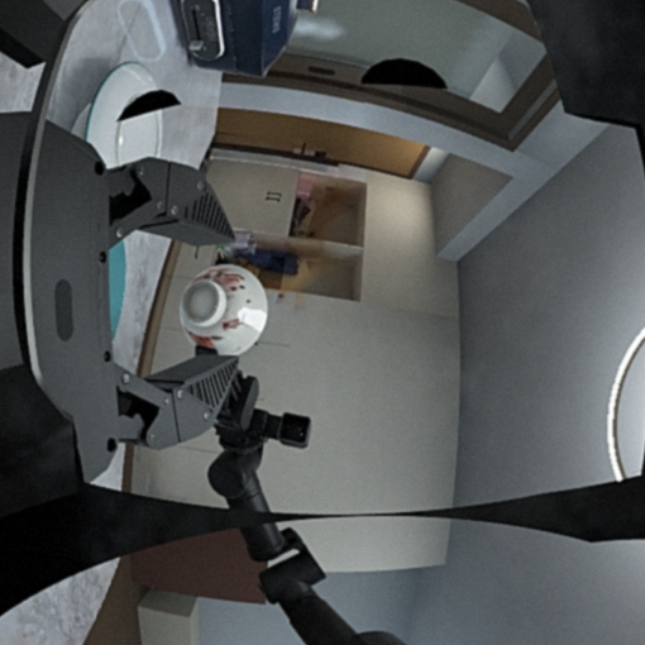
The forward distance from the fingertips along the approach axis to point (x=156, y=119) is 128 mm.
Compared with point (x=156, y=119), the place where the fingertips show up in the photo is lower.
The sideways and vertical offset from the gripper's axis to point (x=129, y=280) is 295 mm to the left and 36 mm up.
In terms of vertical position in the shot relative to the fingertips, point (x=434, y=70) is further up.
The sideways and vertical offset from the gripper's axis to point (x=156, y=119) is 159 mm to the left and 226 mm up.
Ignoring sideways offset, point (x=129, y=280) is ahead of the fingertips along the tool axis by 269 mm.
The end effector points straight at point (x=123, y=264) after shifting 240 mm to the left and 52 mm up.
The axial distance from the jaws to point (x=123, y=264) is 187 mm.
